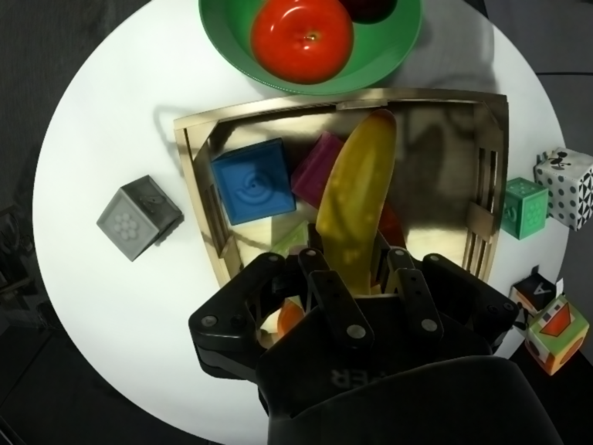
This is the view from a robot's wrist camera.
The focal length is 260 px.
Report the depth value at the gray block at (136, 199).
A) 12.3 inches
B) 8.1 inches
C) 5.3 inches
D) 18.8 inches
B) 8.1 inches
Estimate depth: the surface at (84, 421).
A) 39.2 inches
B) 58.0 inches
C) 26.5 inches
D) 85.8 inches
C) 26.5 inches
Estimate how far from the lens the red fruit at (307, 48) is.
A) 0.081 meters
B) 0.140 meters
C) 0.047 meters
B) 0.140 meters
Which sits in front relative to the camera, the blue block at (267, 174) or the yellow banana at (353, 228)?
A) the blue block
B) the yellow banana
B) the yellow banana
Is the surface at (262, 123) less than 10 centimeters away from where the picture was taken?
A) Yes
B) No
B) No
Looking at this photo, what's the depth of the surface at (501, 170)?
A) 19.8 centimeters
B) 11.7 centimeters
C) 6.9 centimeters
A) 19.8 centimeters
